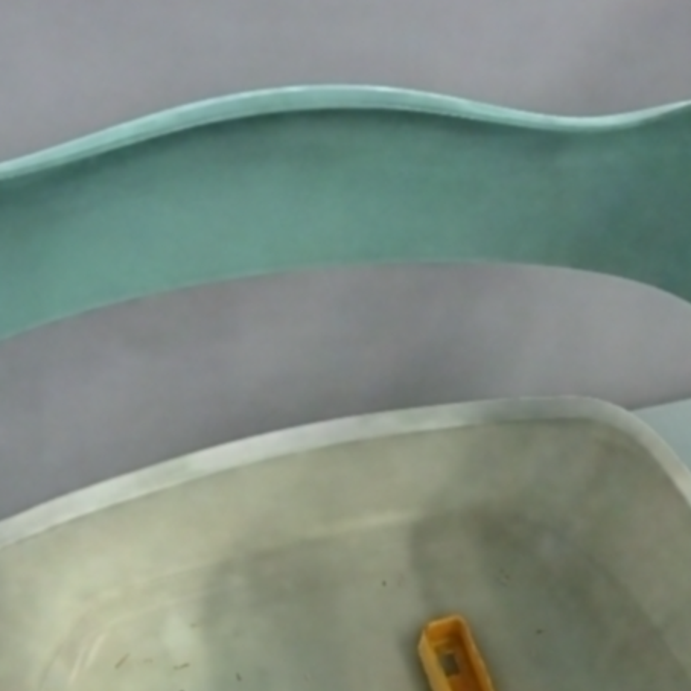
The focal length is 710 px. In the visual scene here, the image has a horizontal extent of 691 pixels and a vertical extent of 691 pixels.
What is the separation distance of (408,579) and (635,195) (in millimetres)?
211

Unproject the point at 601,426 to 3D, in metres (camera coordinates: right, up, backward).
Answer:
(0.112, -0.033, -0.296)

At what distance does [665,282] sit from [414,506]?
0.527 ft

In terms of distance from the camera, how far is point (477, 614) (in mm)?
318

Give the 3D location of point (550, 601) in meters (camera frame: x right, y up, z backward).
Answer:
(0.102, -0.123, -0.323)

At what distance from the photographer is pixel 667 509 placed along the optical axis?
0.902 feet

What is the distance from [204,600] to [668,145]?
0.272 metres

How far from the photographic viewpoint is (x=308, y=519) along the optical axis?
31.7 cm

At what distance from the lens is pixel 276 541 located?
320 millimetres

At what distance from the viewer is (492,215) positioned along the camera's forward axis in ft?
0.722

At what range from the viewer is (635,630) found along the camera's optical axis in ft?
0.980

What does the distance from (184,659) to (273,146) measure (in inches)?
9.13

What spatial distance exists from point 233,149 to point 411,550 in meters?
0.226

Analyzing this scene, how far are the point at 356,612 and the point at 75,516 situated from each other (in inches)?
5.57

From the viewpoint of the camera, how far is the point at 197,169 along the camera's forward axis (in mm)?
184

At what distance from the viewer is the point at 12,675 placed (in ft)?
0.828

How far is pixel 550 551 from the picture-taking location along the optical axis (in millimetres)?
337

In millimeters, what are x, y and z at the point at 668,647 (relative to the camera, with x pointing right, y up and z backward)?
(150, -131, -280)
